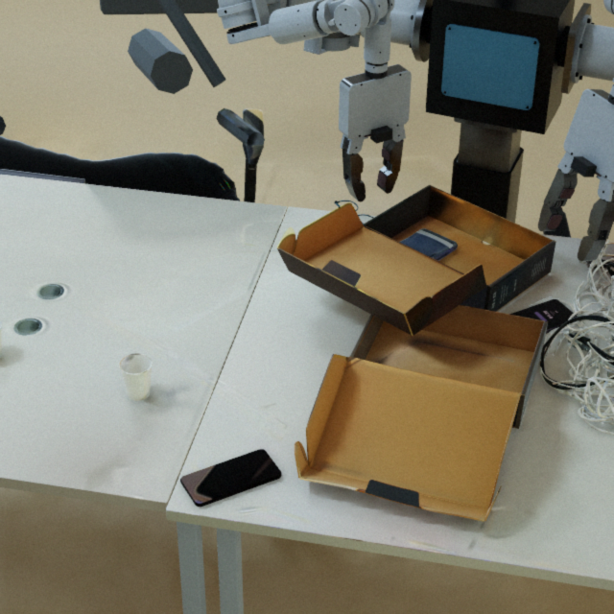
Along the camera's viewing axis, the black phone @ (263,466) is 2.28 m out.
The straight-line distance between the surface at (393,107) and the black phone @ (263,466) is 0.89 m.
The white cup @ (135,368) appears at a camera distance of 2.45 m.
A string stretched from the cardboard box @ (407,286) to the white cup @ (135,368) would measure 0.57 m.
